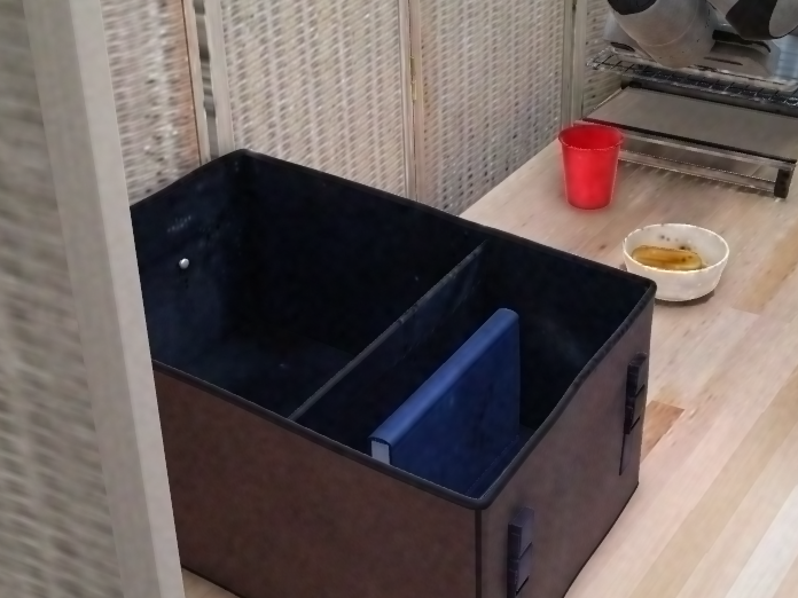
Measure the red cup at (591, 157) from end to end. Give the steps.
Real size: about 10.4 cm
Endpoints: (591, 123), (591, 209)
Size in the image = 209 - 123 = 86 px
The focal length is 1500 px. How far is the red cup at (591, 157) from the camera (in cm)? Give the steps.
Depth = focal length * real size / size in the image = 1500 * 10.4 / 86 = 181.4 cm
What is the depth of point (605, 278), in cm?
122.6
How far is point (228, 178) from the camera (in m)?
1.432
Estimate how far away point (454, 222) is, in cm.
130.5
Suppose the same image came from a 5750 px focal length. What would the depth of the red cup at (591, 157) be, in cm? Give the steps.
Depth = focal length * real size / size in the image = 5750 * 10.4 / 86 = 695.3 cm
